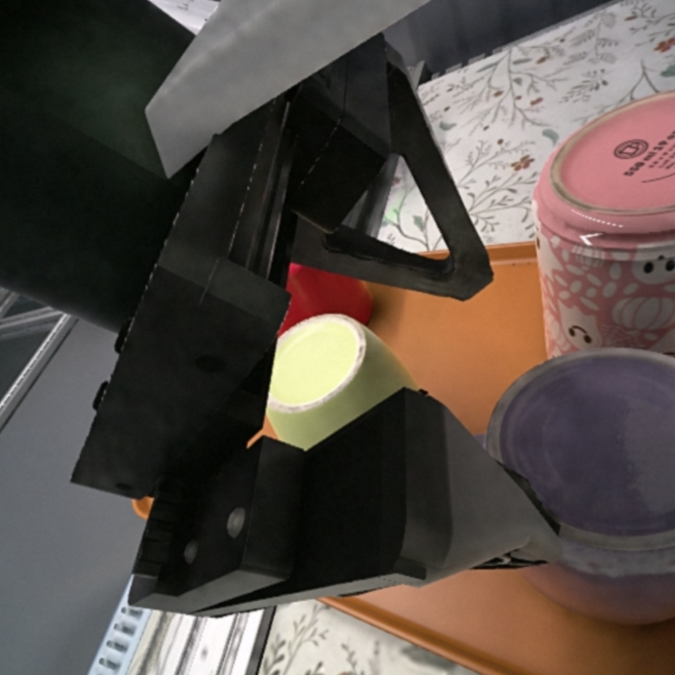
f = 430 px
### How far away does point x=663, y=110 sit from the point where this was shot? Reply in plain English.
I'd estimate 7.5 inches.

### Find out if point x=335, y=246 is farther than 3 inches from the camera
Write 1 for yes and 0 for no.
1

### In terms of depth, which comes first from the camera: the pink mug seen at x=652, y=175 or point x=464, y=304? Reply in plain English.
The pink mug seen at x=652, y=175 is closer to the camera.

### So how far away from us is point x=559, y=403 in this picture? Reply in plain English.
Maybe 6.1 inches.

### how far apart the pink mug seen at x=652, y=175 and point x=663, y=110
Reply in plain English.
It's about 1.5 inches.

